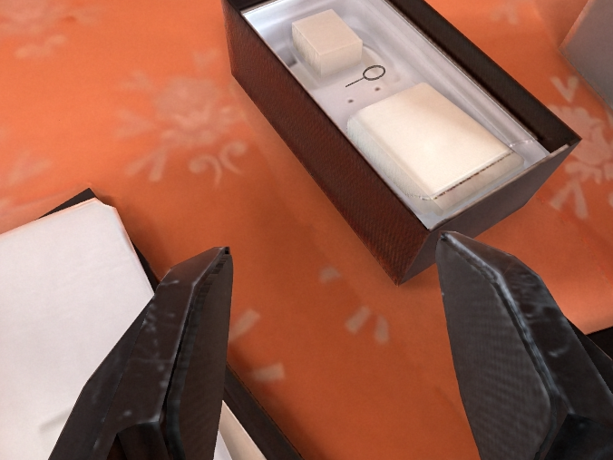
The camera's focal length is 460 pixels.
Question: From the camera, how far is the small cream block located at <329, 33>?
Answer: Roughly 269 millimetres.

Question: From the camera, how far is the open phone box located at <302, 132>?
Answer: Roughly 254 millimetres.

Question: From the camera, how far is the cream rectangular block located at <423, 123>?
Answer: Roughly 240 millimetres.

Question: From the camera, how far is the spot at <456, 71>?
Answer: Roughly 259 millimetres.

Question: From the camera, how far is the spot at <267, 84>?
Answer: Roughly 265 millimetres.

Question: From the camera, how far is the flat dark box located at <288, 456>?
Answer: Roughly 197 millimetres.

